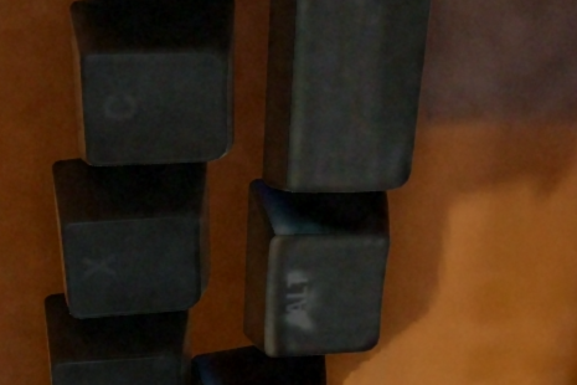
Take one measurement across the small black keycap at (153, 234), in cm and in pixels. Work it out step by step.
Physical size ≈ 1.8 cm
Edges: (58, 239), (209, 232)
Size in pixels = √((209 − 58)² + (239 − 232)²) = 151 px
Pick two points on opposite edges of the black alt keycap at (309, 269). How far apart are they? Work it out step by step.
Physical size ≈ 1.8 cm
Edges: (245, 267), (385, 273)
Size in pixels = √((385 − 245)² + (273 − 267)²) = 140 px
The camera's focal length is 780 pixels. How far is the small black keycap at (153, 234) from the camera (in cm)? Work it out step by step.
Distance = focal length × physical size / size in pixels = 780 × 1.8 / 151 = 9.3 cm
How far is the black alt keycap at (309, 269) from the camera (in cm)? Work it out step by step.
Distance = focal length × physical size / size in pixels = 780 × 1.8 / 140 = 10.0 cm
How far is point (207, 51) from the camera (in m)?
0.078
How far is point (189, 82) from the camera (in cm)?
7.9
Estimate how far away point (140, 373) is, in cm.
9.0
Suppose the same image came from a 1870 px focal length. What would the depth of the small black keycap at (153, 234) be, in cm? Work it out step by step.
Distance = focal length × physical size / size in pixels = 1870 × 1.8 / 151 = 22.3 cm
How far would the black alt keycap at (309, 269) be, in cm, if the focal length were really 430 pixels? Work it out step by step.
Distance = focal length × physical size / size in pixels = 430 × 1.8 / 140 = 5.5 cm
